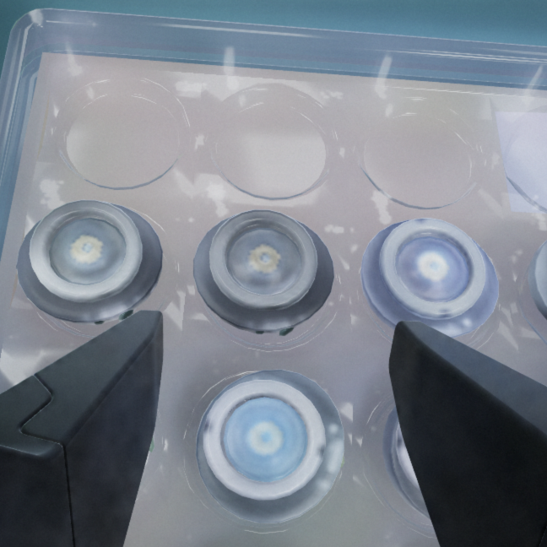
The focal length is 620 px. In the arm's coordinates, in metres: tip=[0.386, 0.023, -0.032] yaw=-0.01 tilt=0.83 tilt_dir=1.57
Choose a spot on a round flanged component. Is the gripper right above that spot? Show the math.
Round flanged component: pixel (62, 268)
Going straight down, the gripper lands at: (260, 399)
Error right in the image ≈ -0.054 m
Error up in the image ≈ 0.034 m
Image right, in the arm's axes = (cos(yaw), sin(yaw)) = (cos(-0.01), sin(-0.01)) = (1.000, -0.010)
Image up, in the arm's axes = (-sin(yaw), cos(yaw)) = (0.010, 1.000)
Move = error right × image right + error up × image up = -0.054 × (1.000, -0.010) + 0.034 × (0.010, 1.000) = (-0.054, 0.035) m
Goal = tip + move = (0.386, 0.023) + (-0.054, 0.035) = (0.332, 0.058) m
Length of the move = √((-0.054)² + 0.035²) = 0.064 m
Lined up (within 0.02 m)? 0.064 ≥ 0.02, so no
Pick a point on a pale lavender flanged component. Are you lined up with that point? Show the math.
Pale lavender flanged component: pixel (408, 283)
Going straight down, the gripper lands at: (260, 399)
Error right in the image ≈ 0.041 m
Error up in the image ≈ 0.034 m
Image right, in the arm's axes = (cos(yaw), sin(yaw)) = (cos(-0.01), sin(-0.01)) = (1.000, -0.010)
Image up, in the arm's axes = (-sin(yaw), cos(yaw)) = (0.010, 1.000)
Move = error right × image right + error up × image up = 0.041 × (1.000, -0.010) + 0.034 × (0.010, 1.000) = (0.041, 0.034) m
Goal = tip + move = (0.386, 0.023) + (0.041, 0.034) = (0.427, 0.057) m
Length of the move = √(0.041² + 0.034²) = 0.053 m
Lined up (within 0.02 m)? 0.053 ≥ 0.02, so no
